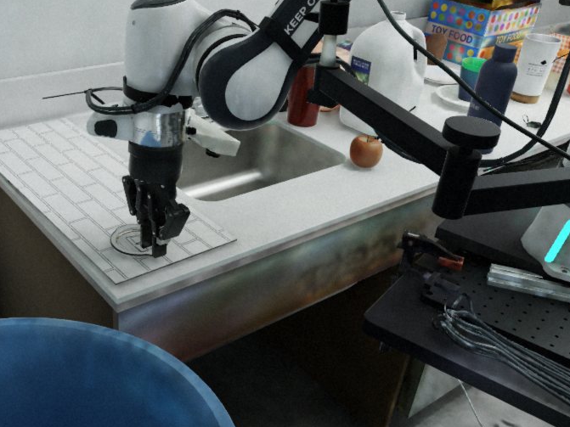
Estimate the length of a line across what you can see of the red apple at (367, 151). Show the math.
Actual span: about 6.4 cm
Edges: (349, 151), (383, 151)
Span in the image = 383 - 349 = 34 px
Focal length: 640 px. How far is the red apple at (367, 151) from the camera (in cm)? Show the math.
Distance from the camera = focal length * actual span / span in the image = 640 * 6.4 / 34 = 120.5 cm
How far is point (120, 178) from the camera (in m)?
1.15
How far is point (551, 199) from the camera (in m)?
0.49
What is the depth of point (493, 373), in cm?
84.6
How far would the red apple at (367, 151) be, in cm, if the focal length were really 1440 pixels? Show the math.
Distance from the camera = focal length * actual span / span in the image = 1440 * 6.4 / 34 = 271.1 cm
